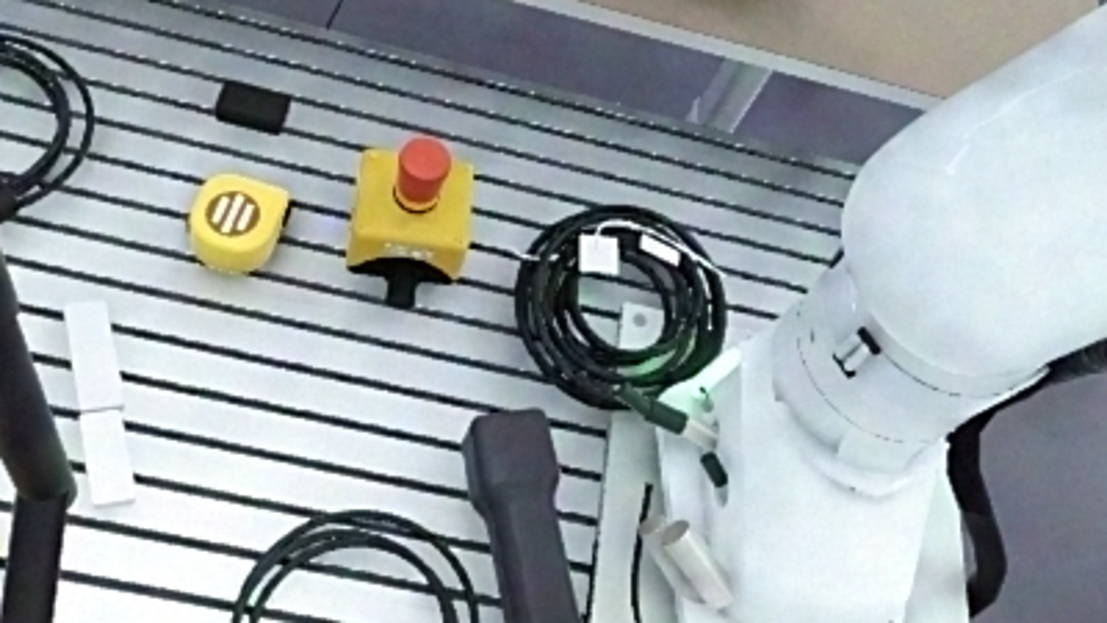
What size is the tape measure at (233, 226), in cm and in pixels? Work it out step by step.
Actual size ≈ 6.2 cm
Opposite edges: (213, 268), (255, 183)
Size in the image = √((255 - 213)² + (268 - 183)²) = 95 px
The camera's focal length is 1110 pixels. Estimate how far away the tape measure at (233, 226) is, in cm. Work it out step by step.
Depth = focal length × actual size / size in the image = 1110 × 6.2 / 95 = 72.4 cm
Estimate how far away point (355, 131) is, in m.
0.83
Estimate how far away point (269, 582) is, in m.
0.64
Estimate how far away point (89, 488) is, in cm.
64.0
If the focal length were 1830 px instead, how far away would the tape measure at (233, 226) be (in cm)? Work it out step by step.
Depth = focal length × actual size / size in the image = 1830 × 6.2 / 95 = 119.4 cm
